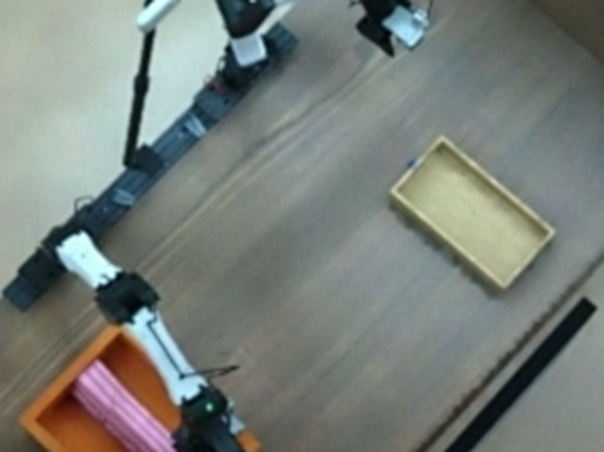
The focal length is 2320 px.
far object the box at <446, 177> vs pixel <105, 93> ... Pixel <105, 93>.
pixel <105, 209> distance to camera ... 4.60 m.
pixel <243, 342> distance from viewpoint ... 4.56 m.
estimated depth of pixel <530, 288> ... 4.63 m.
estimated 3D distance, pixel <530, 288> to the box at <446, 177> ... 0.28 m.
